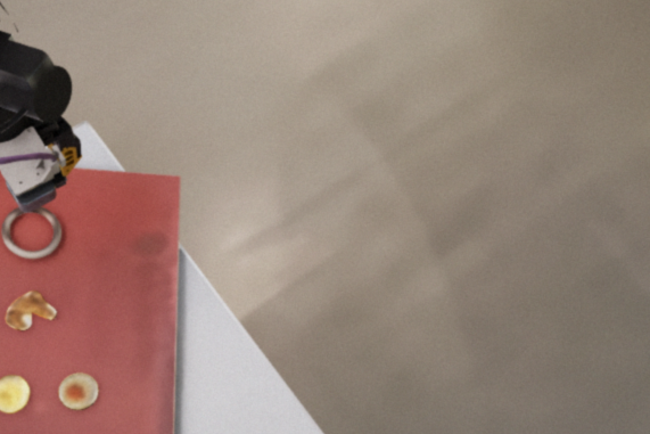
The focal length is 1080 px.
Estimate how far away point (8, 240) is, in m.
1.330
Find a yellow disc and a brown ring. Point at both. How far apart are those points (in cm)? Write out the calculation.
Yellow disc: at (6, 395), depth ≈ 126.5 cm
Brown ring: at (15, 214), depth ≈ 134.5 cm
Offset across the image ≈ 21.7 cm
Depth offset = 134.5 − 126.5 = 8.0 cm
Total distance = √(offset across the image² + depth offset²) = √(21.7² + 8.0²) = 23.1 cm
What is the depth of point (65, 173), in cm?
123.7
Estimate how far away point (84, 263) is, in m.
1.344
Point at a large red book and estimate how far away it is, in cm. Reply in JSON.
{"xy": [117, 311], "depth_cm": 132.8}
